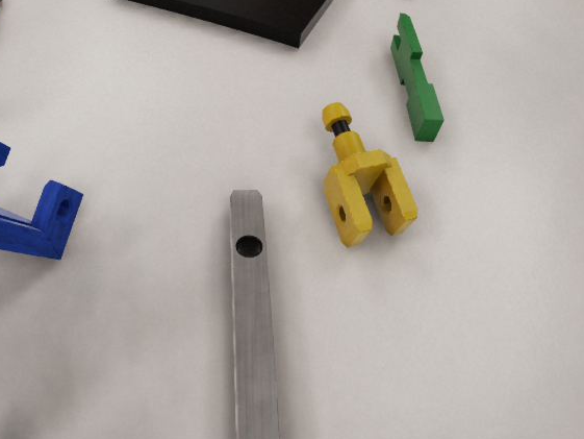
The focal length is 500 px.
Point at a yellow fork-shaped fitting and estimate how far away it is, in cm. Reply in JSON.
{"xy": [355, 181], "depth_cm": 18.2}
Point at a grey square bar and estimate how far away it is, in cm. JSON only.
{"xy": [259, 435], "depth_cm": 12.8}
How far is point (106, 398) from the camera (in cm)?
14.8
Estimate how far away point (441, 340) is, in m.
0.160
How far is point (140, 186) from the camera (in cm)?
20.8
